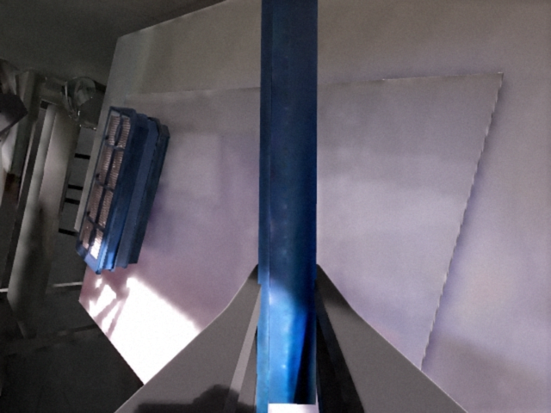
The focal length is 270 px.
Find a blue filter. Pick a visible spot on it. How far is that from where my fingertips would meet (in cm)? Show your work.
Where the fingertips would meet: pixel (287, 275), depth ~ 10.9 cm
Blue filter: pixel (152, 187), depth ~ 37.0 cm
Ahead = object depth - fingertip depth = 37.0 - 10.9 = 26.1 cm
Right of the fingertips ~ -17.1 cm
Down from the fingertips ~ -5.4 cm
Straight-line distance = sqrt(ahead**2 + right**2 + down**2) = sqrt(26.1**2 + (-17.1)**2 + (-5.4)**2) = 31.7 cm
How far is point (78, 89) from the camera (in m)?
0.791
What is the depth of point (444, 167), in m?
0.175
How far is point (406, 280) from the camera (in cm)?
18.0
